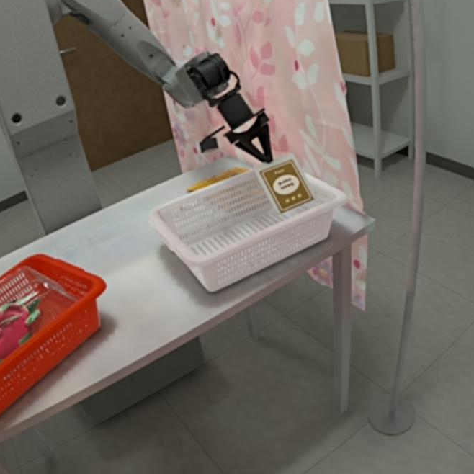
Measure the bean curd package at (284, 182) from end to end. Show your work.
Real span ≈ 10.9 cm
Edges: (273, 160), (297, 207)
Apparent span = √((297 − 273)² + (207 − 160)²) = 53 px
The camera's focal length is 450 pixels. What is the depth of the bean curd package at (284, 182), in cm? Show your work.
Distance = focal length × real span / apparent span = 450 × 10.9 / 53 = 92.5 cm
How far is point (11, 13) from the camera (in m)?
0.887
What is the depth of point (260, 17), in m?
0.939
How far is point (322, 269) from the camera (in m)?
1.249
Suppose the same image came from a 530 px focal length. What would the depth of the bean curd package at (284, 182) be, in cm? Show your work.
Distance = focal length × real span / apparent span = 530 × 10.9 / 53 = 109.0 cm
